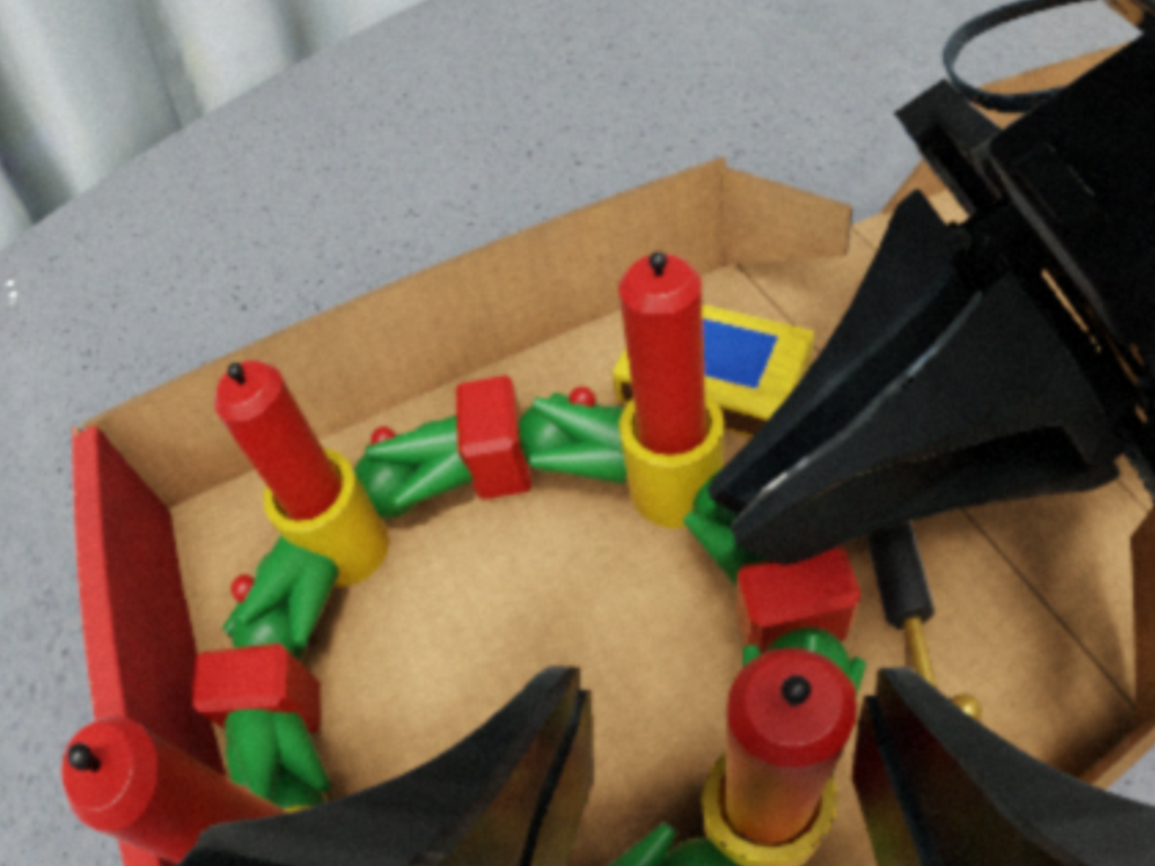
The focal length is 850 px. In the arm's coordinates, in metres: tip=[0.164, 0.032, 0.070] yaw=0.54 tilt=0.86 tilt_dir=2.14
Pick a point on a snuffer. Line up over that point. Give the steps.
Snuffer: pixel (903, 608)
Going straight down, the gripper lands at: (724, 780)
Gap right in the image ~ 0.039 m
Gap up in the image ~ 0.042 m
Image right, in the arm's axes = (cos(yaw), sin(yaw)) = (cos(0.54), sin(0.54)) = (0.858, 0.514)
Image up, in the arm's axes = (-sin(yaw), cos(yaw)) = (-0.514, 0.858)
Move = gap right * image right + gap up * image up = 0.039 * (0.858, 0.514) + 0.042 * (-0.514, 0.858) = (0.012, 0.056) m
Goal = tip + move = (0.164, 0.032) + (0.012, 0.056) = (0.176, 0.088) m
Distance to move = sqrt(0.012**2 + 0.056**2) = 0.057 m
Lined up already (within 0.02 m)? 0.057 >= 0.02, so no
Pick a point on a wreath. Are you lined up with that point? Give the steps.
Wreath: pixel (284, 702)
Going straight down, the gripper lands at: (724, 780)
Gap right in the image ~ -0.093 m
Gap up in the image ~ 0.012 m
Image right, in the arm's axes = (cos(yaw), sin(yaw)) = (cos(0.54), sin(0.54)) = (0.858, 0.514)
Image up, in the arm's axes = (-sin(yaw), cos(yaw)) = (-0.514, 0.858)
Move = gap right * image right + gap up * image up = -0.093 * (0.858, 0.514) + 0.012 * (-0.514, 0.858) = (-0.086, -0.038) m
Goal = tip + move = (0.164, 0.032) + (-0.086, -0.038) = (0.078, -0.006) m
Distance to move = sqrt((-0.086)**2 + (-0.038)**2) = 0.094 m
Lined up (within 0.02 m)? 0.094 >= 0.02, so no
